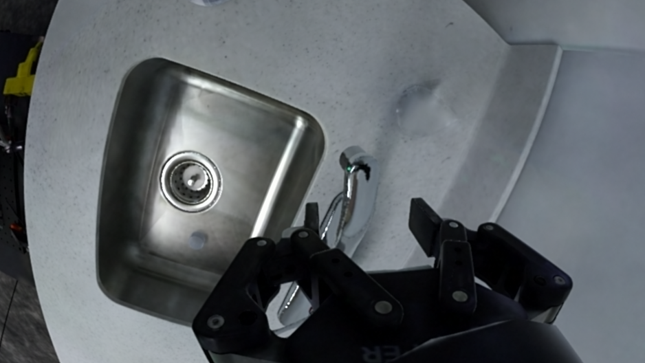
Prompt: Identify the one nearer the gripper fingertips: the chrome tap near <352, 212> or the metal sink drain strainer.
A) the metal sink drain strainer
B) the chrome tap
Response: B

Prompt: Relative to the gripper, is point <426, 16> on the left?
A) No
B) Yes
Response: A

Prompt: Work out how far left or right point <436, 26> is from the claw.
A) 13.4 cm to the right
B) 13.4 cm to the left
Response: A

